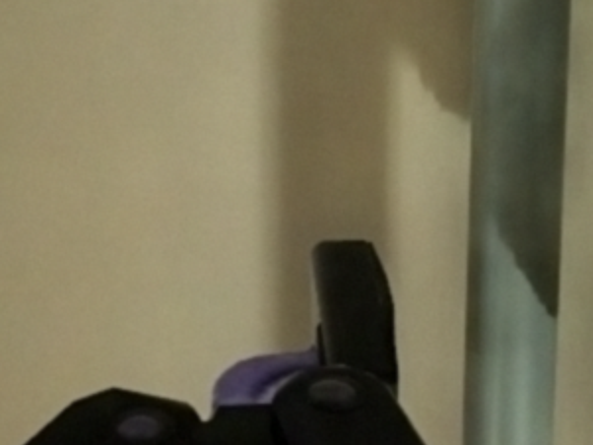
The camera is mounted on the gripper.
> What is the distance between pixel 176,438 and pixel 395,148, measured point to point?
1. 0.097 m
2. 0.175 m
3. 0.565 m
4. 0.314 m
1
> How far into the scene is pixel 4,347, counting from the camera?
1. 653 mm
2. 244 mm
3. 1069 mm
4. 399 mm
2
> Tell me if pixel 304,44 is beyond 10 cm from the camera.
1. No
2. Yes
2
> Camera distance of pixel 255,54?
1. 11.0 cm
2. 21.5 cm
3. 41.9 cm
2
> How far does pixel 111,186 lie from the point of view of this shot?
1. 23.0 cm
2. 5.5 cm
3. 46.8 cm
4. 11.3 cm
1
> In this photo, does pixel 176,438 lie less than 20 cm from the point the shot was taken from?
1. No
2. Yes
2
